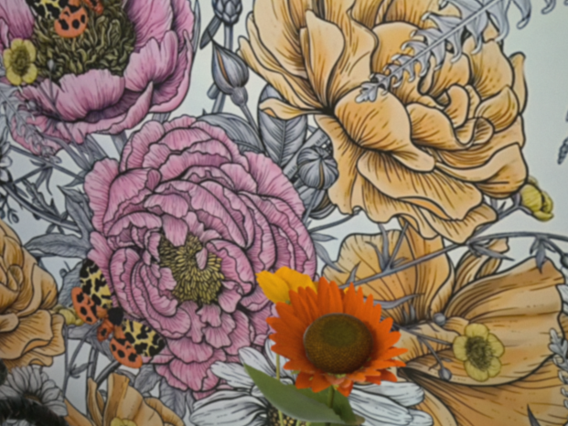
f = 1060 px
Does the camera see the orange sunflower at <333, 327> from a shorter distance than point <526, 278>? (Y/N)
Y
Which one is closer to the lens, point <165, 375> or point <260, 48>, in this image? Reply in plain English.
point <260, 48>
Depth check: which is nearer the camera, point <11, 163> or point <240, 54>? Reply in plain English.
That's point <240, 54>.
Along the viewing direction, how far away is point <112, 31>? Roughly is fine. Reply in plain English.
128 centimeters or so.
The orange sunflower at <333, 327> and point <240, 54>: distance? Roughly is fine. Reply in plain English.
I'd say 54 centimeters.
how far is it point <165, 375> to point <11, 163>
Roughly is fine. Reply in plain English.
About 35 centimeters, straight-line.
Estimate the distance from the camera to point <447, 277>. Roughly is fine. Reply in plain English.
Depth: 114 centimeters.
